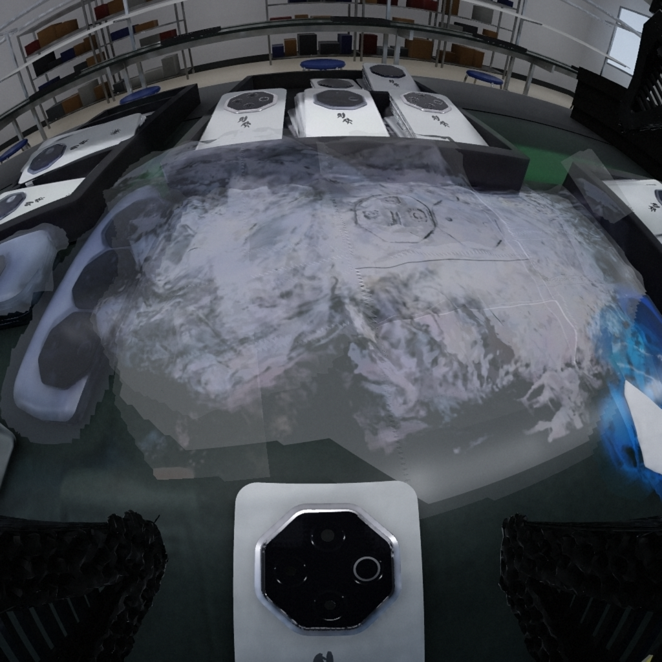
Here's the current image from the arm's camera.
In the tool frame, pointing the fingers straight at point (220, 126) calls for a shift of 106mm left and 263mm up.
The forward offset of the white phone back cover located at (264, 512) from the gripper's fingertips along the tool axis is 54mm.
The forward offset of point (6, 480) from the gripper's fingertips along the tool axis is 47mm.
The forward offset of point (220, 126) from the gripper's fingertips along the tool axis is 180mm.
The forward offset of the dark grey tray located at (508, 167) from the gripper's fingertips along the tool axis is 140mm.
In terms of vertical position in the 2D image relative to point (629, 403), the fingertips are further down.
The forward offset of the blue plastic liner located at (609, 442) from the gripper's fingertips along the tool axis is 62mm.
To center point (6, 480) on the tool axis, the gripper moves 188mm left and 28mm down.
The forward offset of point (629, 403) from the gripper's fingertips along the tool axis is 69mm.
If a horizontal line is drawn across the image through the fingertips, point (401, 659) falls below it.
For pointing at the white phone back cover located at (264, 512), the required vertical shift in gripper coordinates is down.
